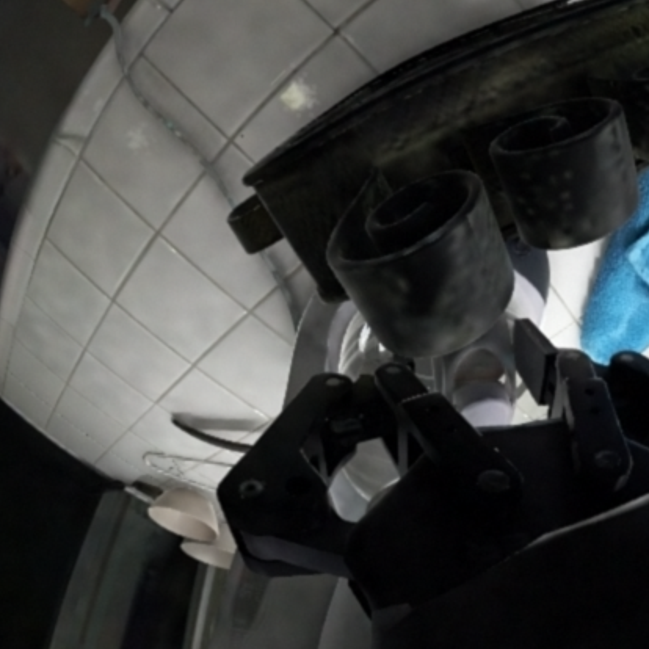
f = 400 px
How far is the bowl at pixel (181, 516) from where the picture was taken? Report lengths in centimeters. Format: JSON Answer: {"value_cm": 65.6}
How far is the point at (232, 594) from where the picture was taken? Report lengths in centimeters. Format: JSON Answer: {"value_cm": 16.2}
How far is the point at (264, 500) from where the picture was taken? Report lengths in centimeters. Format: JSON Answer: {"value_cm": 7.7}
How far is the point at (240, 422) from where the picture was taken? Report lengths in centimeters. Format: JSON Answer: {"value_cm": 48.4}
How far is the point at (381, 77) from where the picture was taken? Report lengths in centimeters. Format: JSON Answer: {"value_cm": 21.3}
How far is the point at (524, 77) from where the picture was taken? Report lengths in centimeters. Format: JSON Answer: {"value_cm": 7.4}
What's the distance to the point at (579, 223) from the camera position? Report lengths in centimeters. Format: JSON Answer: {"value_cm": 5.3}
